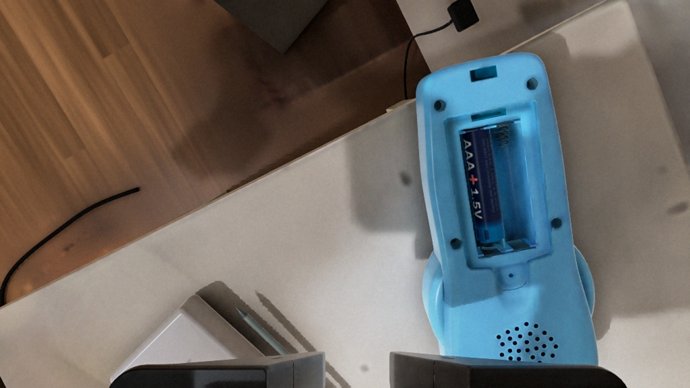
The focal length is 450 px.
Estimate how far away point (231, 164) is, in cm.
92.7
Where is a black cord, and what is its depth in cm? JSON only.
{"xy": [56, 231], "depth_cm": 94.8}
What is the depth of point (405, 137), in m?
0.196
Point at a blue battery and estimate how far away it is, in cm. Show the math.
Position in the image: (481, 209)
Endpoints: (469, 187), (497, 182)
Span in the image = √((497 − 469)² + (187 − 182)²) = 28 px
Real span ≈ 1.1 cm
Distance = focal length × real span / span in the image = 450 × 1.1 / 28 = 17.7 cm
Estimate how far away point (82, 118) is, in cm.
91.6
